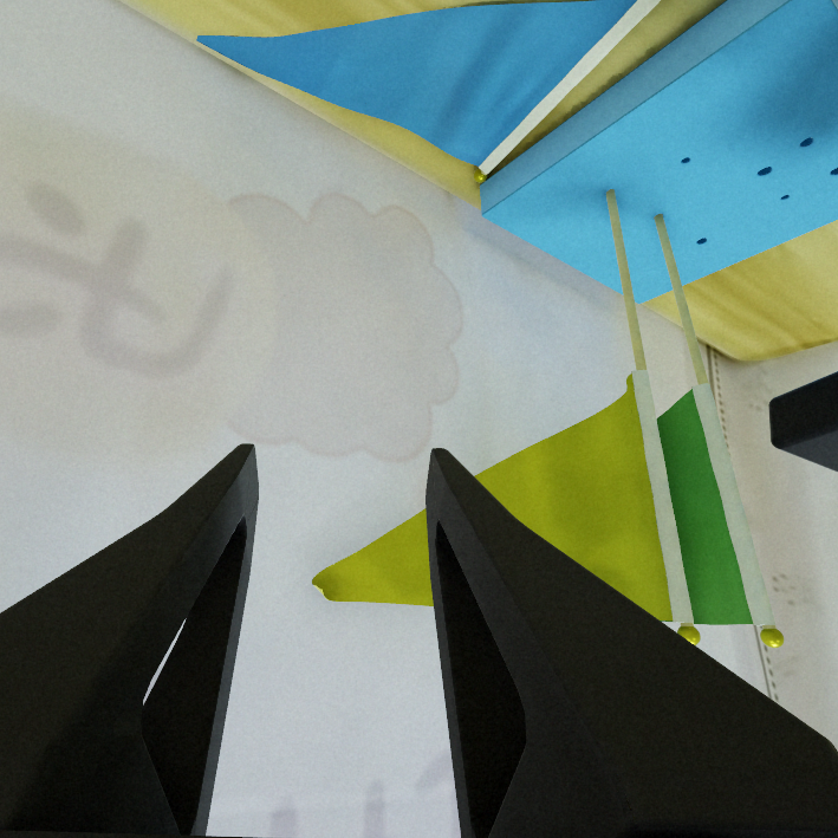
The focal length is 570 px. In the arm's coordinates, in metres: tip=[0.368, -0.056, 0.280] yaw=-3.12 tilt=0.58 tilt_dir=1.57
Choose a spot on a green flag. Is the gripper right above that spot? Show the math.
Green flag: pixel (713, 518)
Spot straight below the gripper: above the image
Error right in the image ~ 0.200 m
Error up in the image ~ -0.197 m
Image right, in the arm's axes = (cos(yaw), sin(yaw)) = (cos(-3.12), sin(-3.12)) = (-1.000, -0.022)
Image up, in the arm's axes = (-sin(yaw), cos(yaw)) = (0.022, -1.000)
Move = error right * image right + error up * image up = 0.200 * (-1.000, -0.022) + (-0.197) * (0.022, -1.000) = (-0.204, 0.193) m
Goal = tip + move = (0.368, -0.056) + (-0.204, 0.193) = (0.164, 0.137) m
Length of the move = sqrt((-0.204)**2 + 0.193**2) = 0.281 m
Lined up (within 0.02 m)? 0.281 >= 0.02, so no
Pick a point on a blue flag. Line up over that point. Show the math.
Blue flag: pixel (487, 62)
Spot straight below the gripper: above the image
Error right in the image ~ 0.072 m
Error up in the image ~ -0.112 m
Image right, in the arm's axes = (cos(yaw), sin(yaw)) = (cos(-3.12), sin(-3.12)) = (-1.000, -0.022)
Image up, in the arm's axes = (-sin(yaw), cos(yaw)) = (0.022, -1.000)
Move = error right * image right + error up * image up = 0.072 * (-1.000, -0.022) + (-0.112) * (0.022, -1.000) = (-0.074, 0.110) m
Goal = tip + move = (0.368, -0.056) + (-0.074, 0.110) = (0.294, 0.054) m
Length of the move = sqrt((-0.074)**2 + 0.110**2) = 0.133 m
Lined up before moving (within 0.02 m)? 0.133 >= 0.02, so no
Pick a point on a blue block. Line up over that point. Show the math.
Blue block: pixel (774, 73)
Spot straight below the gripper: above the image
Error right in the image ~ 0.215 m
Error up in the image ~ -0.095 m
Image right, in the arm's axes = (cos(yaw), sin(yaw)) = (cos(-3.12), sin(-3.12)) = (-1.000, -0.022)
Image up, in the arm's axes = (-sin(yaw), cos(yaw)) = (0.022, -1.000)
Move = error right * image right + error up * image up = 0.215 * (-1.000, -0.022) + (-0.095) * (0.022, -1.000) = (-0.217, 0.090) m
Goal = tip + move = (0.368, -0.056) + (-0.217, 0.090) = (0.151, 0.034) m
Length of the move = sqrt((-0.217)**2 + 0.090**2) = 0.235 m
Lined up before moving (within 0.02 m)? 0.235 >= 0.02, so no
